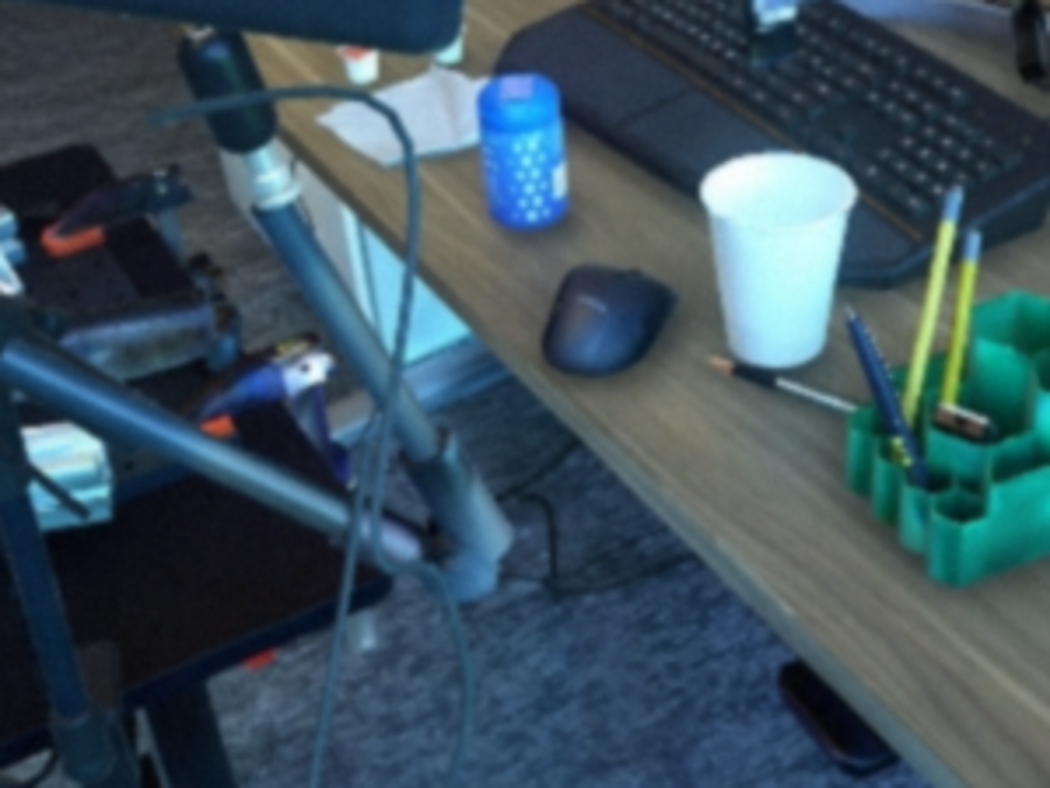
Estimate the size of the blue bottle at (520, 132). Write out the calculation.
True size ≈ 10.9 cm
Endpoints: (516, 73), (529, 230)
Size in the image = sqrt((529 - 516)^2 + (230 - 73)^2) = 158 px
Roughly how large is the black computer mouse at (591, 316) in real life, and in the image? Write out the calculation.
True size ≈ 6.5 cm
Endpoints: (556, 299), (650, 346)
Size in the image = sqrt((650 - 556)^2 + (346 - 299)^2) = 105 px
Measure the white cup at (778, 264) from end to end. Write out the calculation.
True size ≈ 12.8 cm
Endpoints: (778, 154), (778, 366)
Size in the image = 366 - 154 = 212 px
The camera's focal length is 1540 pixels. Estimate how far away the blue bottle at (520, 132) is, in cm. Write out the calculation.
Distance = focal length * true size / size in the image = 1540 * 10.9 / 158 = 106.2 cm
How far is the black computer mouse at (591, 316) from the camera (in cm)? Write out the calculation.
Distance = focal length * true size / size in the image = 1540 * 6.5 / 105 = 95.3 cm
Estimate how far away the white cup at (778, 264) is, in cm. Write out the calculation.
Distance = focal length * true size / size in the image = 1540 * 12.8 / 212 = 93.0 cm
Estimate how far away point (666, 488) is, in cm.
84.9
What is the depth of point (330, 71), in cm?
134.5
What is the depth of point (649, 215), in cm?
109.4
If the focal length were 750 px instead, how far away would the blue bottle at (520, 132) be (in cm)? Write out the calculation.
Distance = focal length * true size / size in the image = 750 * 10.9 / 158 = 51.7 cm
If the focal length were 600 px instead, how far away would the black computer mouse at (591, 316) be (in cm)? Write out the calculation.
Distance = focal length * true size / size in the image = 600 * 6.5 / 105 = 37.1 cm
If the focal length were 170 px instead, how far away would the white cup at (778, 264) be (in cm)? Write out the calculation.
Distance = focal length * true size / size in the image = 170 * 12.8 / 212 = 10.3 cm
